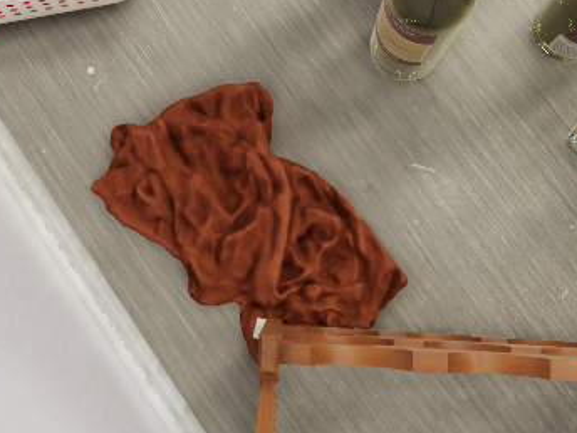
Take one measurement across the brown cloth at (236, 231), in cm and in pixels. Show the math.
Physical size ~ 16.0 cm
Opposite edges: (186, 269), (315, 173)
Size in the image = sqrt((315 - 186)**2 + (269 - 173)**2) = 161 px
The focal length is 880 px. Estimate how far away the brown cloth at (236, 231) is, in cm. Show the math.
Distance from the camera = focal length * physical size / size in the image = 880 * 16.0 / 161 = 87.5 cm
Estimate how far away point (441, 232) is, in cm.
88.9
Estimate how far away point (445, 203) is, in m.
0.89
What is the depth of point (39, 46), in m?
0.92
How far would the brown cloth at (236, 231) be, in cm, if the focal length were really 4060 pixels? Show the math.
Distance from the camera = focal length * physical size / size in the image = 4060 * 16.0 / 161 = 403.5 cm
